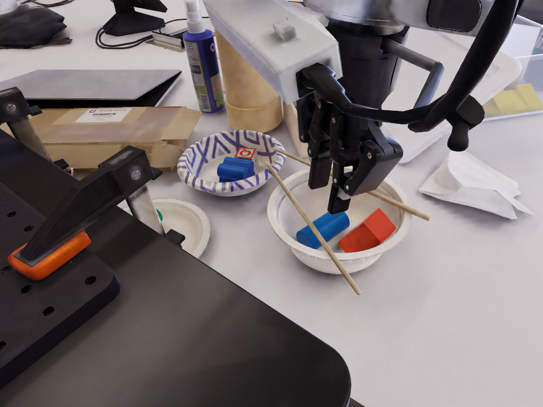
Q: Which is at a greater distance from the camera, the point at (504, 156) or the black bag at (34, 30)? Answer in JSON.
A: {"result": "black bag at (34, 30)"}
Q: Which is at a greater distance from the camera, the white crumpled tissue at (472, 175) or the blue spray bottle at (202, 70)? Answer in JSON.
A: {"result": "blue spray bottle"}
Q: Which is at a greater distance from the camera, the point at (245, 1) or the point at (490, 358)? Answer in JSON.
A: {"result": "point at (490, 358)"}
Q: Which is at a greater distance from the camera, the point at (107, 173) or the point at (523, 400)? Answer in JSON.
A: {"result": "point at (523, 400)"}
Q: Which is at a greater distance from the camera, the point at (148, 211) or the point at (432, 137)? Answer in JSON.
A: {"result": "point at (432, 137)"}
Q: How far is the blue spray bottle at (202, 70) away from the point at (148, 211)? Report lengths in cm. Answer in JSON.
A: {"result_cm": 43.4}
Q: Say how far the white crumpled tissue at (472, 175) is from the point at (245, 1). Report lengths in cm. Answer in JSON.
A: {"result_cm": 36.1}
